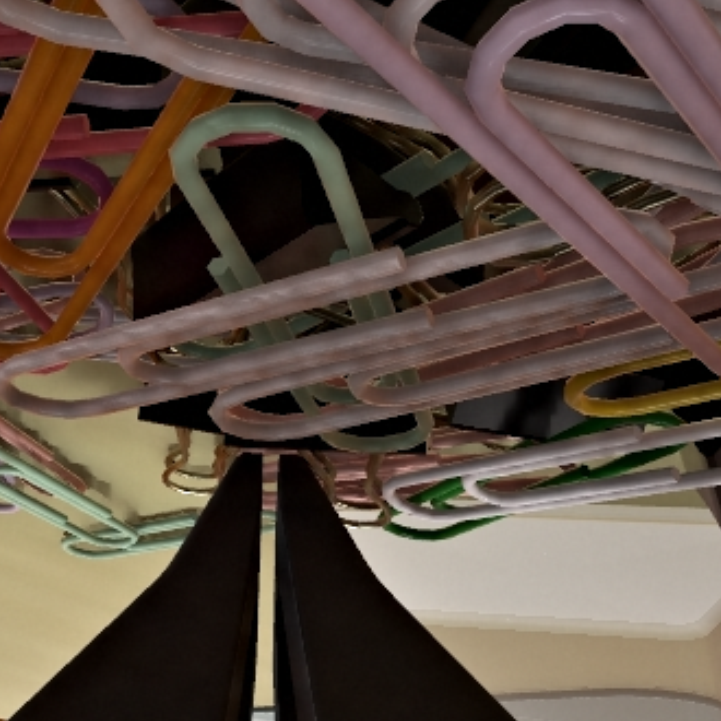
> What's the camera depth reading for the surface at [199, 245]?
6.1 centimetres
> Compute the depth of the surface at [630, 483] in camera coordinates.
9.1 centimetres
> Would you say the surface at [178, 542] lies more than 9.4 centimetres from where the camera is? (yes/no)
Yes
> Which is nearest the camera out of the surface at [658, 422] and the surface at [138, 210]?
The surface at [138, 210]
